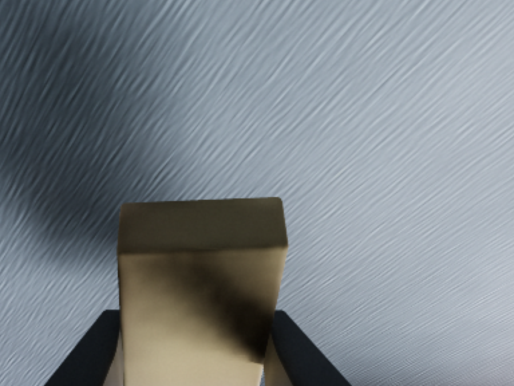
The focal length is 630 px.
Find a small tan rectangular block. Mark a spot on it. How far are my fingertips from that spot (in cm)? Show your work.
Where the fingertips would meet: pixel (199, 320), depth ≈ 13.2 cm
Small tan rectangular block: pixel (213, 341), depth ≈ 12.4 cm
Ahead = object depth - fingertip depth = 12.4 - 13.2 = -0.8 cm
Right of the fingertips ≈ 0.2 cm
Down from the fingertips ≈ 0.2 cm
Total distance = √(ahead² + right² + down²) = √((-0.8)² + 0.2² + 0.2²) = 0.8 cm
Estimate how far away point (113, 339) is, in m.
0.117
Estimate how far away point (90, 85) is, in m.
0.119
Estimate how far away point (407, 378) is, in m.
0.209
